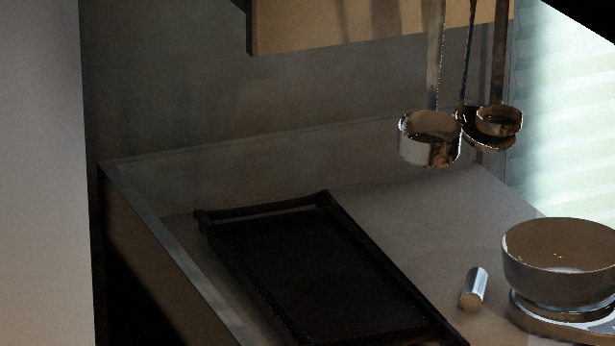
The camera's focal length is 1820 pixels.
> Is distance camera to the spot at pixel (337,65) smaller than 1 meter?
No.
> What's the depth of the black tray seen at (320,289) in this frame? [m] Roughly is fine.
The camera is 2.6 meters from the black tray seen at (320,289).
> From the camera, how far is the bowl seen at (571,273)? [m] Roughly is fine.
2.4 meters, roughly.
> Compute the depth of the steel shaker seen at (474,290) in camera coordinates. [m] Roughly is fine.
I'd estimate 2.6 meters.
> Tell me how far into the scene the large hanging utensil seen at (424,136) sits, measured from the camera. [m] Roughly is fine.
2.1 meters.
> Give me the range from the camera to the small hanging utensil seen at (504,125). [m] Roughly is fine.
2.1 meters from the camera.
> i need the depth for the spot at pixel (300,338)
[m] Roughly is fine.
It's 2.4 meters away.
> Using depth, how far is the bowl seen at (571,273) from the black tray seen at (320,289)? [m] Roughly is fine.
Roughly 0.4 meters in a straight line.
